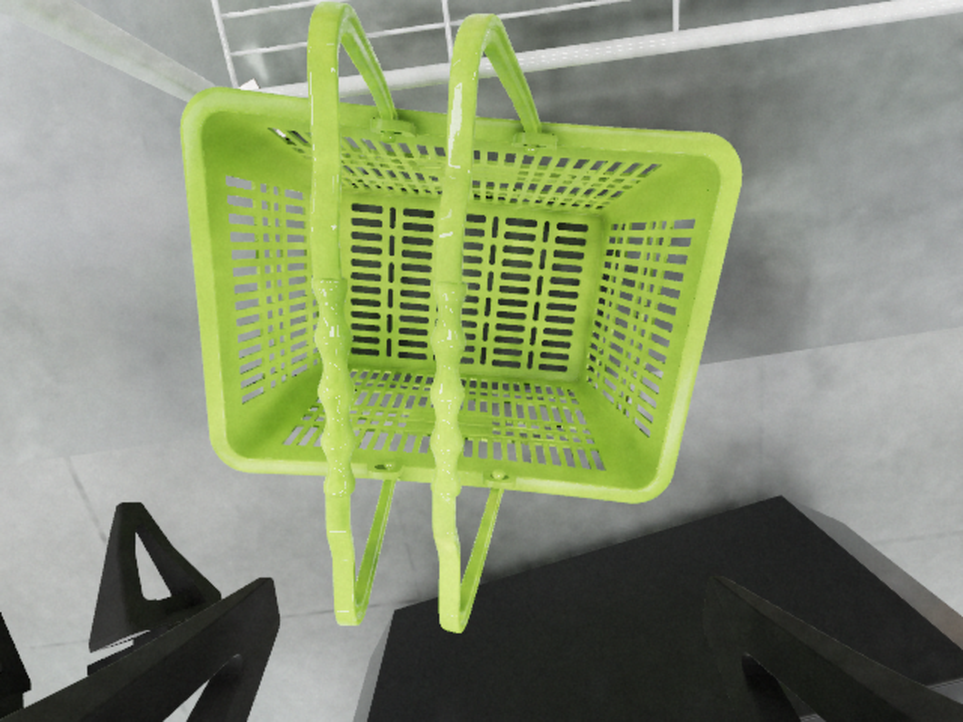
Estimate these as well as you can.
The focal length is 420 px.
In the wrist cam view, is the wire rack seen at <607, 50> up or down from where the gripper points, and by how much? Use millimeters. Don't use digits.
two hundred thirteen millimetres up

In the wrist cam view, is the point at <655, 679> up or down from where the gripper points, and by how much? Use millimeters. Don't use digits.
two hundred seventy-two millimetres down

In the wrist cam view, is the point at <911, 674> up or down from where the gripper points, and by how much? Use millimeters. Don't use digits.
two hundred fourteen millimetres down

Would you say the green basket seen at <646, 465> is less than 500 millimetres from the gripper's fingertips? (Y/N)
Y

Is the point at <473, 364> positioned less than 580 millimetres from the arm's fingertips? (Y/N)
Y

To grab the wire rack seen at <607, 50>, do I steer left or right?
right

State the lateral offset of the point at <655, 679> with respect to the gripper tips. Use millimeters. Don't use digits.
one hundred forty-two millimetres right

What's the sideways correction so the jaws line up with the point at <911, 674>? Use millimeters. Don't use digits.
two hundred ninety-nine millimetres right

